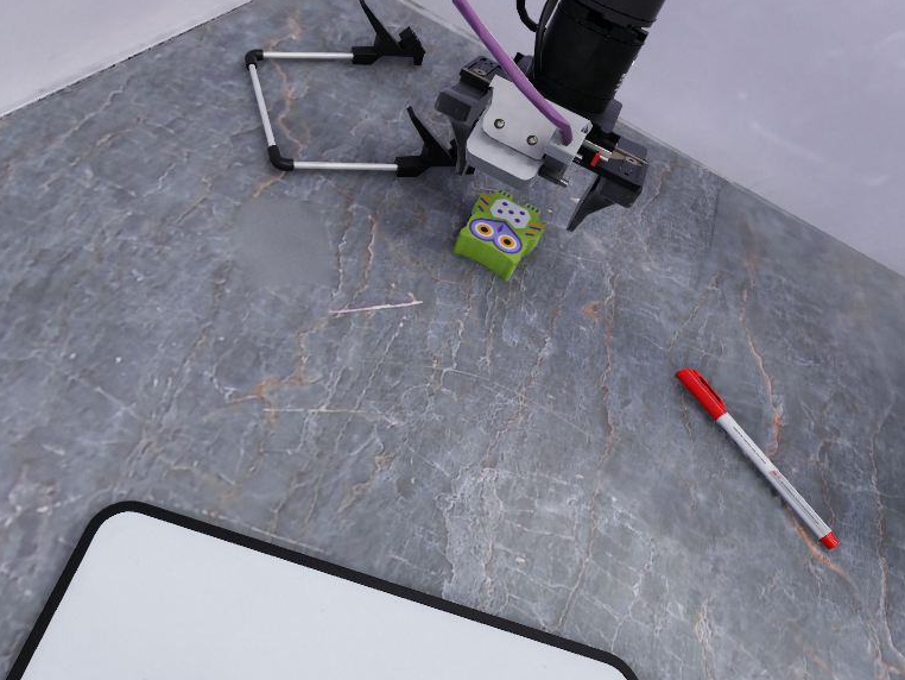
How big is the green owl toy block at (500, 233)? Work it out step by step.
Physical size: about 5.8 cm
Opposite edges: (469, 216), (532, 250)
Apparent size = sqrt((532 - 469)^2 + (250 - 216)^2) = 72 px
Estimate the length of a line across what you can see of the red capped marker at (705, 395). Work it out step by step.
Physical size: about 3.9 cm
Opposite edges: (683, 369), (722, 414)
Apparent size = sqrt((722 - 683)^2 + (414 - 369)^2) = 60 px
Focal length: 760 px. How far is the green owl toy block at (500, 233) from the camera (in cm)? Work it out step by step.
Distance = focal length * physical size / apparent size = 760 * 5.8 / 72 = 61.2 cm
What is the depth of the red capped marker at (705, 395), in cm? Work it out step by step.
Distance = focal length * physical size / apparent size = 760 * 3.9 / 60 = 49.4 cm
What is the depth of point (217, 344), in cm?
48.5
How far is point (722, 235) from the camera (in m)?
0.68
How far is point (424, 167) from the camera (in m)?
0.63
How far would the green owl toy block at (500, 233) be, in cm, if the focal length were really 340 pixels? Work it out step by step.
Distance = focal length * physical size / apparent size = 340 * 5.8 / 72 = 27.4 cm
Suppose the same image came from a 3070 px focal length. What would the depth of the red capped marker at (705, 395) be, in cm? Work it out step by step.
Distance = focal length * physical size / apparent size = 3070 * 3.9 / 60 = 199.6 cm
